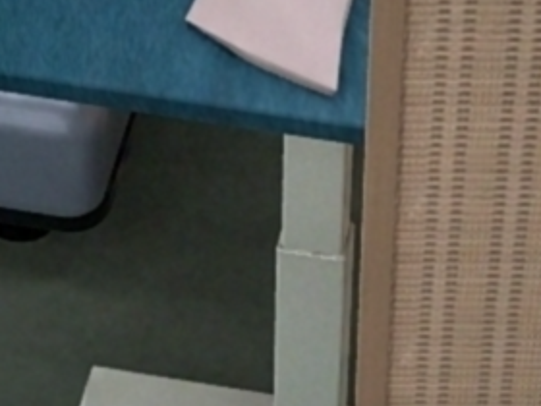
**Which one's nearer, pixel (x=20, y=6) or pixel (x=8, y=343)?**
pixel (x=20, y=6)

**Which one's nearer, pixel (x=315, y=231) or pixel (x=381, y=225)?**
pixel (x=381, y=225)

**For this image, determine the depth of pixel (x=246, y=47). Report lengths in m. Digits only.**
3.18

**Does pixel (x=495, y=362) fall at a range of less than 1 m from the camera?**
Nope.

